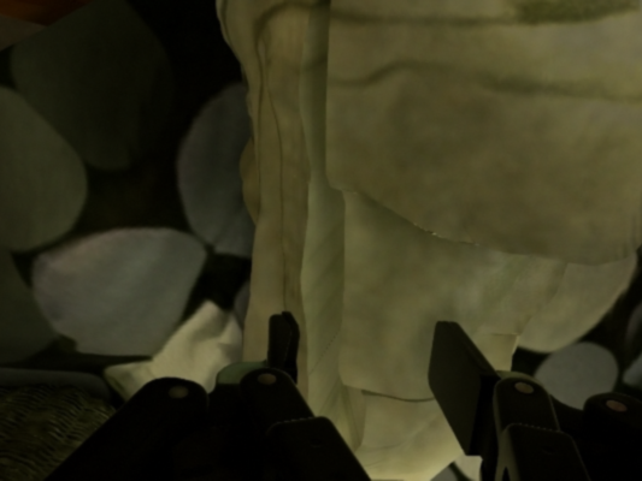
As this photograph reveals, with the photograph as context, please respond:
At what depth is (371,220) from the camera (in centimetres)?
17.9

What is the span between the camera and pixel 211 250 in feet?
1.138

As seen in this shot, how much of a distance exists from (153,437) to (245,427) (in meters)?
0.022

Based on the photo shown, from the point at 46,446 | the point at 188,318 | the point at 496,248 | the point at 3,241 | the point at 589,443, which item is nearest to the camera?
the point at 589,443

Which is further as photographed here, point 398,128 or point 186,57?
point 186,57

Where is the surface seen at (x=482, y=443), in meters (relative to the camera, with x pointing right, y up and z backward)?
(0.039, -0.049, -0.134)

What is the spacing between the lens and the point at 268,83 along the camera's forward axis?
17.3 centimetres

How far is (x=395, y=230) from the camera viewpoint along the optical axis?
176mm

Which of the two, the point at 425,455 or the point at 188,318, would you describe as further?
the point at 188,318

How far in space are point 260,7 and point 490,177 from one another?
0.096m

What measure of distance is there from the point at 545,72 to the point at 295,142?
0.076 metres

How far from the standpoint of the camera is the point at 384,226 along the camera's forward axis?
177 millimetres

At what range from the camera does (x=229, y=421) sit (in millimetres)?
115

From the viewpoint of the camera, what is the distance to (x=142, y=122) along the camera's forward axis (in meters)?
0.280

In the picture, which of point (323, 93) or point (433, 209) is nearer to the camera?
point (433, 209)

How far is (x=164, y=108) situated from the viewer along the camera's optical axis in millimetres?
280

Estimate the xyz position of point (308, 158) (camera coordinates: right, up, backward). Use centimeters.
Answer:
(-0.4, 2.6, -17.7)

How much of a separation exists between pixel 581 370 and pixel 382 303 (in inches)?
9.76

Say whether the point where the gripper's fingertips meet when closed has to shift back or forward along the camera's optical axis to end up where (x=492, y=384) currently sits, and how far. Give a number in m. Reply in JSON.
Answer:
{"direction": "back", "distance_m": 0.038}

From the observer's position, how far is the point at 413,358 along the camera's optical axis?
19.6cm

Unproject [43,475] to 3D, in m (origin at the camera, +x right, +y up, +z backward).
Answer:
(-0.149, -0.127, -0.298)

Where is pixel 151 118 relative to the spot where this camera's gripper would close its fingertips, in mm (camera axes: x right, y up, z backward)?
(-98, 94, -108)

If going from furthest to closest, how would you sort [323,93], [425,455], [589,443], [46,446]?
1. [46,446]
2. [425,455]
3. [323,93]
4. [589,443]

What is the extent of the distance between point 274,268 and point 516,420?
11.9 cm

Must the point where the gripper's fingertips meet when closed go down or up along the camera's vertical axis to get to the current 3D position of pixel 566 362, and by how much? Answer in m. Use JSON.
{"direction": "down", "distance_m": 0.049}

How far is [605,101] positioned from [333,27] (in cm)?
7.3

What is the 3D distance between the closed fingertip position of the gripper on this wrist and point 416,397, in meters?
0.052
